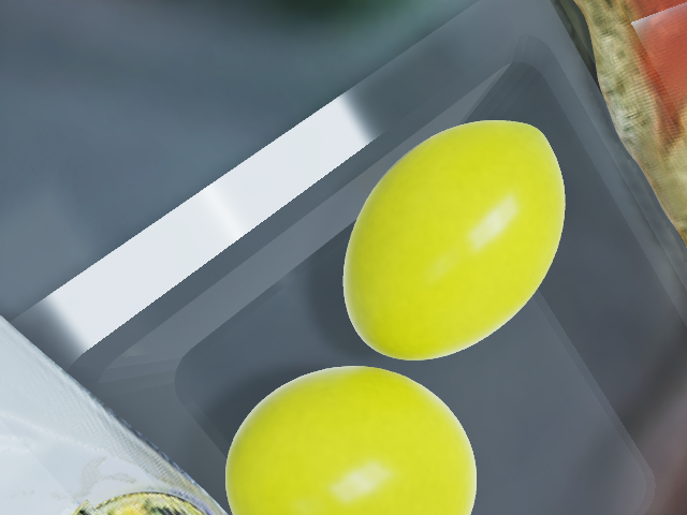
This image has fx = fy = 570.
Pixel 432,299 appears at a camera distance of 5.6 inches.
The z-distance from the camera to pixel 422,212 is 5.6 inches.
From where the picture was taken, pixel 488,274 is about 5.5 inches away.
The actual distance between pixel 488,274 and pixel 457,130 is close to 1.6 inches.
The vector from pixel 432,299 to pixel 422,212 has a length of 0.9 inches.
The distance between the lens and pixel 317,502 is 4.8 inches.
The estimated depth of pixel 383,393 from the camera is 5.5 inches.
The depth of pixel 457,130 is 6.1 inches.
